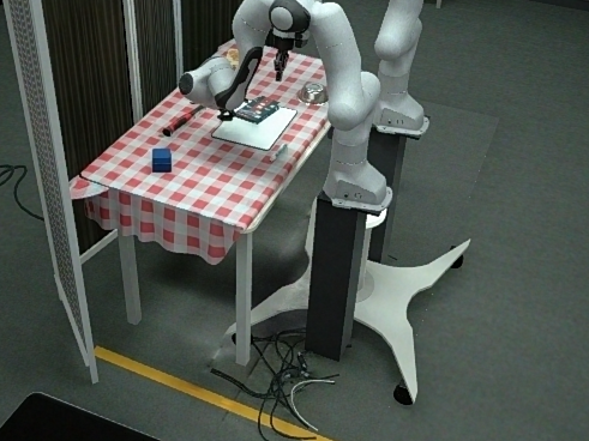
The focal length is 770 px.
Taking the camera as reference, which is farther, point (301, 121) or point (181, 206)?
point (301, 121)

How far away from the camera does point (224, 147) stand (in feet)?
8.756

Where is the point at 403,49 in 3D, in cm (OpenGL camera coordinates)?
(36.8, 57.6, -258.8)

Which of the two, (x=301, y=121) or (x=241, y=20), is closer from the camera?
(x=241, y=20)

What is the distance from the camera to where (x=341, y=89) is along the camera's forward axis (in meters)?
2.201

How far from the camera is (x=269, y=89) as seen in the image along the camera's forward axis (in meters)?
3.015

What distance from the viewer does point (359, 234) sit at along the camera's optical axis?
2.567 metres

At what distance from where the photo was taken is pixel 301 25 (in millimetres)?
2133

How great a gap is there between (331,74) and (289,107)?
2.337 ft

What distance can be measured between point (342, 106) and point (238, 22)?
406 mm

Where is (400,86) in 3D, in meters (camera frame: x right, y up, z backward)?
(0.375, 0.476, -2.731)

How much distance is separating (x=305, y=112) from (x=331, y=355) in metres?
0.916

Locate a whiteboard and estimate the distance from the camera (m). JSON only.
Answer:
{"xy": [275, 126], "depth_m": 2.789}

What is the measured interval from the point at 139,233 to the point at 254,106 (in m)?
0.698

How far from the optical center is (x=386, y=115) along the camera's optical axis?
2.786 metres

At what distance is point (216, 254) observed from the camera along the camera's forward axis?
242.2 cm

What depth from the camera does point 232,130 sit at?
275.5 centimetres

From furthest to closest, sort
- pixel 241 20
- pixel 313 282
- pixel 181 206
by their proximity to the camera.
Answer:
1. pixel 313 282
2. pixel 181 206
3. pixel 241 20
